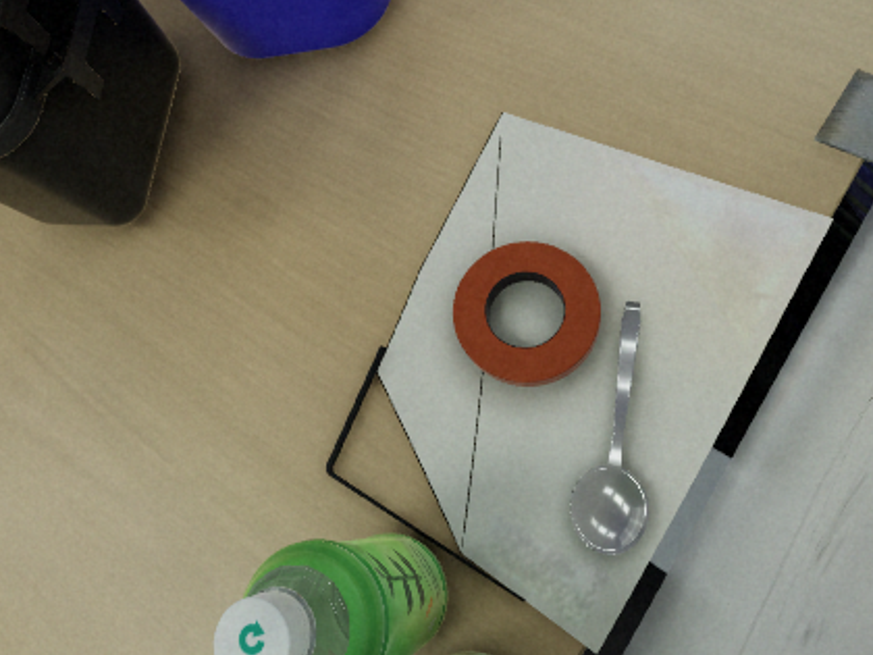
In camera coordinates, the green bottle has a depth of 28.9 cm.
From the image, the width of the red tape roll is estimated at 9.0 cm.
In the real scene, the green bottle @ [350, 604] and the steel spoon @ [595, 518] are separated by 19.1 cm, point to point.
